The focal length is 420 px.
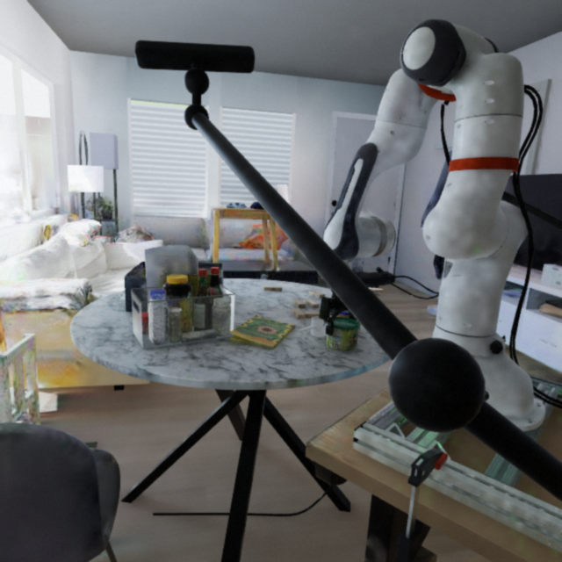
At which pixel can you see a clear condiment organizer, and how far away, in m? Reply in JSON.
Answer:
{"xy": [183, 327], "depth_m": 1.079}

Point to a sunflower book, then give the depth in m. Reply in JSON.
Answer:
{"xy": [259, 328], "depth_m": 1.190}

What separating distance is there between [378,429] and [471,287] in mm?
310

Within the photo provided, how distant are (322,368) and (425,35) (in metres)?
0.702

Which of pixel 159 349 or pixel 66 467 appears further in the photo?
pixel 159 349

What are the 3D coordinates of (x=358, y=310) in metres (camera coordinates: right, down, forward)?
(0.056, 0.021, 0.298)

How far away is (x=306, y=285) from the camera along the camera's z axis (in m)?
1.823

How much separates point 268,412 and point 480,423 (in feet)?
4.344

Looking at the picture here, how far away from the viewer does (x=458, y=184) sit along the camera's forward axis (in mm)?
727

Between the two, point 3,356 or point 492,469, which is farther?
point 3,356

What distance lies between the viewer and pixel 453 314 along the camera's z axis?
0.782 meters

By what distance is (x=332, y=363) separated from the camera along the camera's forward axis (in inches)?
40.18

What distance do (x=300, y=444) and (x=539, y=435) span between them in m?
0.926

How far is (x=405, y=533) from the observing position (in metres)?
0.612

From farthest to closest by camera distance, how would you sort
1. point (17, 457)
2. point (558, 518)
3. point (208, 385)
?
point (208, 385), point (17, 457), point (558, 518)

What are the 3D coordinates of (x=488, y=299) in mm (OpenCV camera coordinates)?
(377, 33, 757)

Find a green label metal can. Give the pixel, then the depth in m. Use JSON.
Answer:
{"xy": [344, 338], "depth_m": 1.086}

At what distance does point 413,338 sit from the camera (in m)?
0.269

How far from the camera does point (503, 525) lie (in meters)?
0.574

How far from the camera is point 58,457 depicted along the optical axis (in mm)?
642
